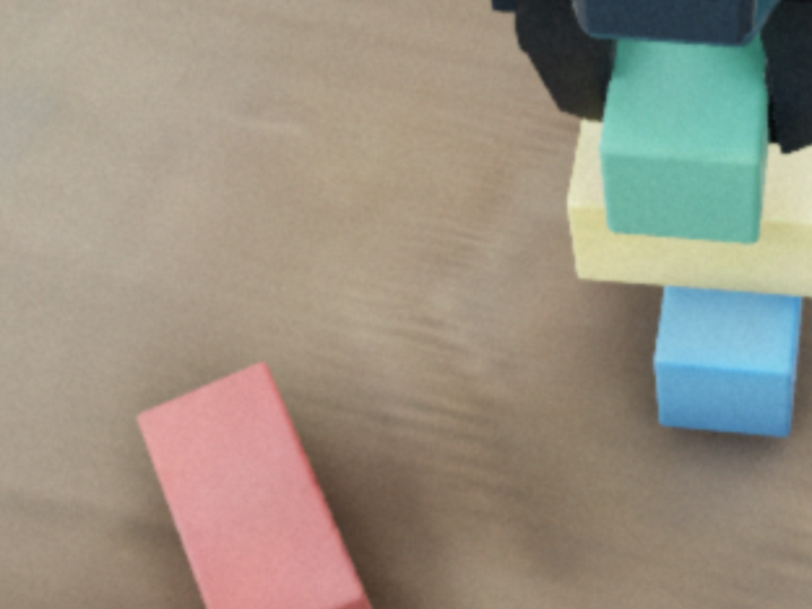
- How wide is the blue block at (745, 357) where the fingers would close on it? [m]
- 0.030 metres
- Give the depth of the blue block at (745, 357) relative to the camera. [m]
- 0.387 metres
